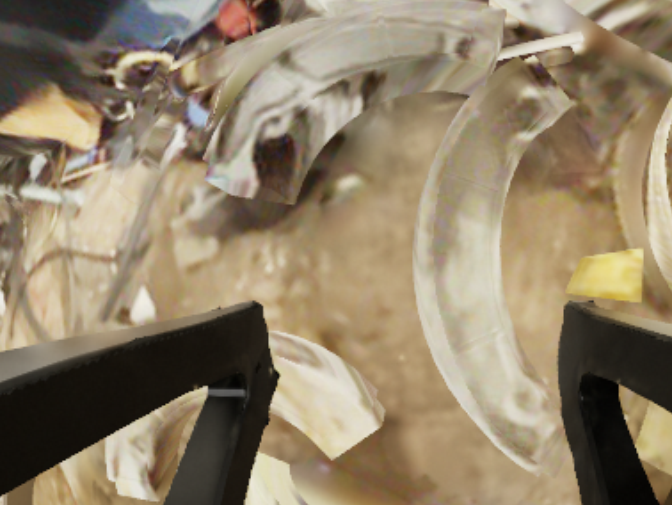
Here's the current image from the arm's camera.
Give the 3D distance separating the small yellow block at x=603, y=276 and the grey half ring at x=507, y=381.
59 mm.
From this vantage point, how far off is the grey half ring at x=507, y=381?
124 mm.
86 mm — is the small yellow block at x=603, y=276 closer than that to the camera? (Y/N)
N.
Depth of pixel x=488, y=235 from the viewer?
130 mm.
Give me the depth of pixel x=345, y=443.
131 mm.
Camera distance of pixel x=265, y=495?
122 mm.
